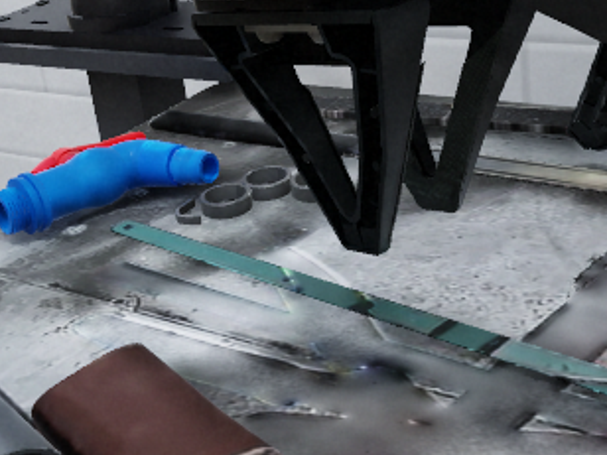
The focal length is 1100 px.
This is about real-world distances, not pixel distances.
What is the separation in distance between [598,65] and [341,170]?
0.175 metres

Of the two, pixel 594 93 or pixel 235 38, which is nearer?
pixel 235 38

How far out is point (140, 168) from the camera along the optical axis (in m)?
0.473

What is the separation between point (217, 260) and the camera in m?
0.412

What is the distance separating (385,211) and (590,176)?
0.161m

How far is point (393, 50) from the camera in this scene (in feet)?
0.883

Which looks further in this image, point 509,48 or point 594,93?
point 594,93

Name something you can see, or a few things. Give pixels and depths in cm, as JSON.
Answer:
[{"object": "blue tap", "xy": [32, 192], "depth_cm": 44.6}, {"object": "green saw blade", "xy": [286, 276], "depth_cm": 39.5}]

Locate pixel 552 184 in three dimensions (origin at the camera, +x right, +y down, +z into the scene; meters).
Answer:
(0.095, -0.017, 0.438)

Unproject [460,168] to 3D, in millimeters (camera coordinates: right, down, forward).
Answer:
(46, -18, 331)

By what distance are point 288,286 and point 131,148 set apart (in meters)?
0.126

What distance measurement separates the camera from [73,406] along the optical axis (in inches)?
12.28

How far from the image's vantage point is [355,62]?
27.5cm

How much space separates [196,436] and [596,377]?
11.4 cm

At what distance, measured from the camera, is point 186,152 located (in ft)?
1.523

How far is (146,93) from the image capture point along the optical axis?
66.3 centimetres

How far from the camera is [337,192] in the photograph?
0.316 metres
